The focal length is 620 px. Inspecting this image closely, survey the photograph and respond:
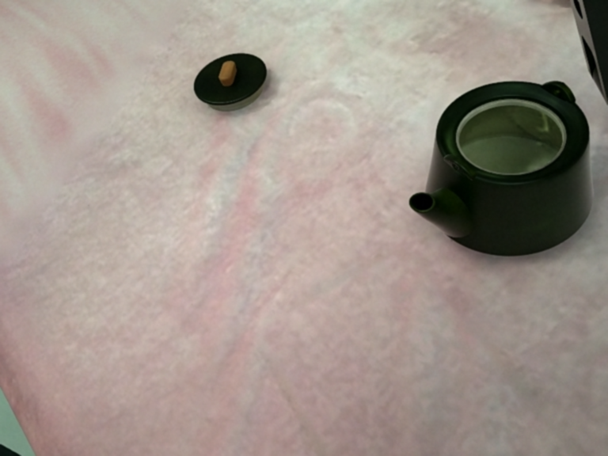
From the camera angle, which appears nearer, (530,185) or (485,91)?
(530,185)

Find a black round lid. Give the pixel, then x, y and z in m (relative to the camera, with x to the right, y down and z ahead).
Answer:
[222,74], at (-0.062, -0.118, 0.478)

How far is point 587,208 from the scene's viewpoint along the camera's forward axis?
1.154ft

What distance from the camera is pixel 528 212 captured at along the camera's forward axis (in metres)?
0.329

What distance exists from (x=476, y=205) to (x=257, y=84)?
21.2 centimetres

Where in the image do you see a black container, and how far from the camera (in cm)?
(502, 189), 32.1 cm

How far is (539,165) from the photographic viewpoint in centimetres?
38.6

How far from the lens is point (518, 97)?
0.358 meters

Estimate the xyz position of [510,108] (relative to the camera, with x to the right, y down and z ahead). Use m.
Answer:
(0.125, -0.072, 0.380)

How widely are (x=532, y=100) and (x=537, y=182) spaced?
0.064m

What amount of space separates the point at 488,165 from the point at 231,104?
0.198m

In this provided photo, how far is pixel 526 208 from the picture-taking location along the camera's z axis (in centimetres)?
32.7

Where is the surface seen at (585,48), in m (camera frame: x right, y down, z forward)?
(0.096, -0.061, 0.213)

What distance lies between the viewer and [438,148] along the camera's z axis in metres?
0.343

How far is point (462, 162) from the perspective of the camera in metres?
0.325

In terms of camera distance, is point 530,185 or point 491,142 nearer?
point 530,185

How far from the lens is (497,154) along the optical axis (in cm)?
39.8

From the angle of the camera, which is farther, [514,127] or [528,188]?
[514,127]
